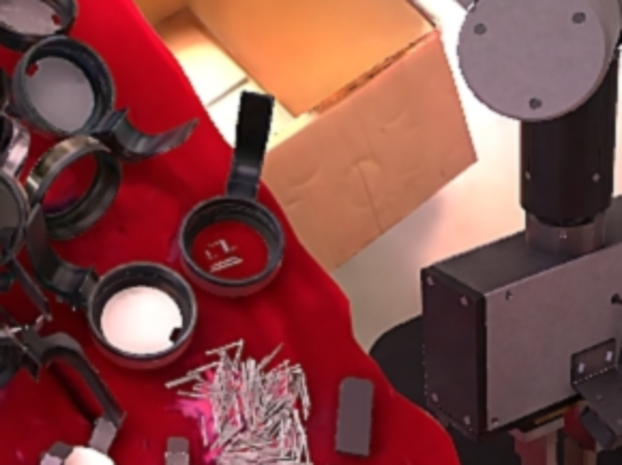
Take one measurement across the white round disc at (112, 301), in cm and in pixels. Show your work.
True span ≈ 11.6 cm
Endpoints: (30, 260), (190, 340)
Span in pixels = √((190 − 30)² + (340 − 260)²) = 179 px
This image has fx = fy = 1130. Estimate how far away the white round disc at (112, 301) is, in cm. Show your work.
Distance from the camera = focal length × true span / span in pixels = 1130 × 11.6 / 179 = 73.2 cm
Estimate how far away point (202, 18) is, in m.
1.85
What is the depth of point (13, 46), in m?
0.81
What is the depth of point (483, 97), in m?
0.43
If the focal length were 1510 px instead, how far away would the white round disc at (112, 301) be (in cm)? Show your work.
Distance from the camera = focal length × true span / span in pixels = 1510 × 11.6 / 179 = 97.9 cm
